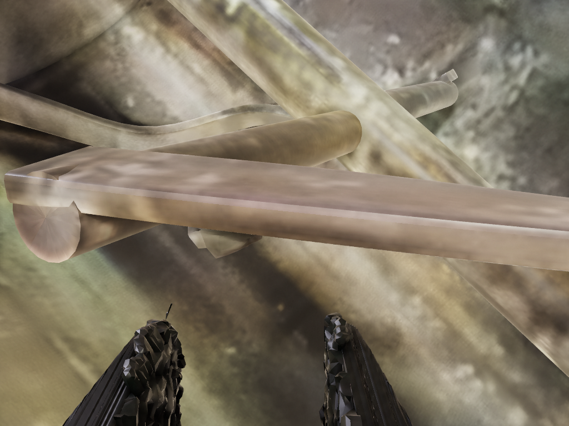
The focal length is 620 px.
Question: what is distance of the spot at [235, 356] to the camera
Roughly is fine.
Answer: about 37 cm

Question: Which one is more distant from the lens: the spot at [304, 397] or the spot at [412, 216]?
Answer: the spot at [304, 397]

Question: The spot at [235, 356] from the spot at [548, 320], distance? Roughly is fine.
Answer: about 20 cm

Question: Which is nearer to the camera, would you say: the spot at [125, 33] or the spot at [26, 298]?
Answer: the spot at [26, 298]

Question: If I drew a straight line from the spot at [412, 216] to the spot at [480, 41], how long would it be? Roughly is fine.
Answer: about 33 cm

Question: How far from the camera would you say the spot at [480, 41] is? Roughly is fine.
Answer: about 39 cm

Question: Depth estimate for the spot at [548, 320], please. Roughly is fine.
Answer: about 22 cm

